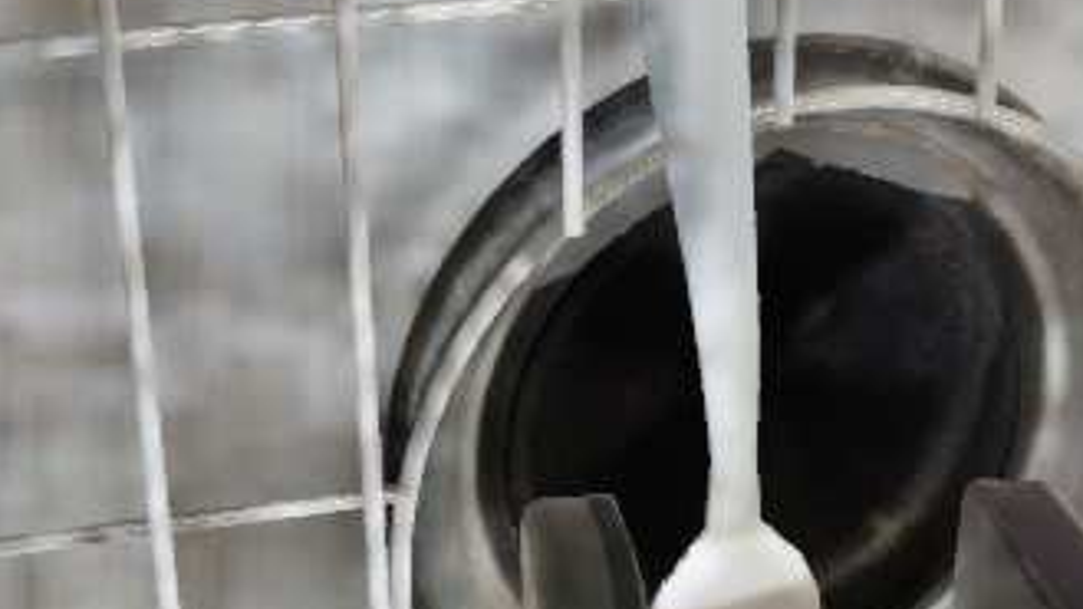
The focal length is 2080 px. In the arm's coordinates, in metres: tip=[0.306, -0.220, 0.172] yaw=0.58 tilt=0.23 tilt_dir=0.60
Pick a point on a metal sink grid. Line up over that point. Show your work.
Metal sink grid: at (462, 347)
Where the gripper would land: (411, 218)
Error right in the image ≈ -0.001 m
Error up in the image ≈ -0.007 m
Image right, in the arm's axes = (cos(yaw), sin(yaw)) = (cos(0.58), sin(0.58)) = (0.836, 0.548)
Image up, in the arm's axes = (-sin(yaw), cos(yaw)) = (-0.548, 0.836)
Move = error right × image right + error up × image up = -0.001 × (0.836, 0.548) + (-0.007) × (-0.548, 0.836) = (0.003, -0.006) m
Target = tip + move = (0.306, -0.220) + (0.003, -0.006) = (0.309, -0.226) m
Length of the move = √(0.003² + (-0.006)²) = 0.007 m
Lined up before moving (within 0.02 m)? 0.007 < 0.02, so yes
